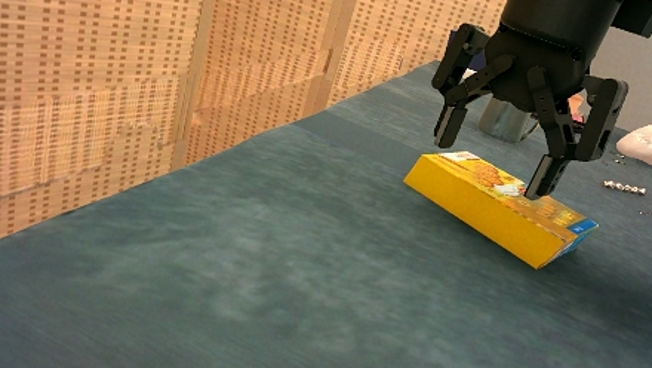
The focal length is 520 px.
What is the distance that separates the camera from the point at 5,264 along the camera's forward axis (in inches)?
10.35

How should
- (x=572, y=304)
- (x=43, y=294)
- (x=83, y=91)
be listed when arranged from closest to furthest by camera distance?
(x=43, y=294), (x=572, y=304), (x=83, y=91)

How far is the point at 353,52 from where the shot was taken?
55.92 inches

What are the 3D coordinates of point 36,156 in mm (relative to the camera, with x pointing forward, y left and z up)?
(957, 530, 50)

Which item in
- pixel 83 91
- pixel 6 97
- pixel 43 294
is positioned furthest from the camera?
pixel 83 91

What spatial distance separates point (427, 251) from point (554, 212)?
14.7 cm

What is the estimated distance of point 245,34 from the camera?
1491mm

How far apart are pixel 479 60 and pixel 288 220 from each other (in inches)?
40.97

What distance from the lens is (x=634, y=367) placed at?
1.134 ft

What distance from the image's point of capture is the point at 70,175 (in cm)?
103.1

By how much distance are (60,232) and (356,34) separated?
3.954 feet

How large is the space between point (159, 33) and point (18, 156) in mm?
346

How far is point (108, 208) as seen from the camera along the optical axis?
0.333 meters

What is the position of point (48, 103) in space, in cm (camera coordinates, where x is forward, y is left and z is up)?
(92.7, 49.2, 14.3)

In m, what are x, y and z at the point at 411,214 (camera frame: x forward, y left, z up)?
(0.462, -0.077, -0.027)

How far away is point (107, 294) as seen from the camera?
26.5 cm

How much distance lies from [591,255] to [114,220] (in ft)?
1.415

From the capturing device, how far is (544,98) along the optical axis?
0.377m

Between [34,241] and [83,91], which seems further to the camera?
[83,91]

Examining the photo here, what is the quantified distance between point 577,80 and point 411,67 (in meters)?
1.126

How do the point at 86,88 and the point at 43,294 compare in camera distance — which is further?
the point at 86,88

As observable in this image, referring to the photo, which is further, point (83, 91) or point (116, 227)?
point (83, 91)

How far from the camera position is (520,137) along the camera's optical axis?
815 mm
